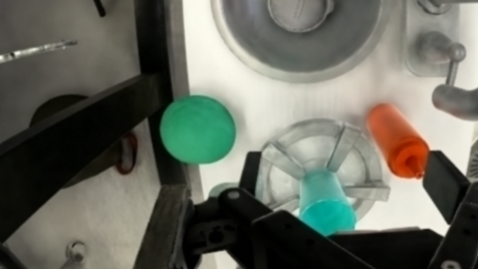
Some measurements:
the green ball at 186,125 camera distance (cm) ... 25
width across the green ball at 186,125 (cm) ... 7
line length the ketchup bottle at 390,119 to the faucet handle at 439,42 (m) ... 0.08
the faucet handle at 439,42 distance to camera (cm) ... 24
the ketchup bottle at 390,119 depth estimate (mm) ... 258
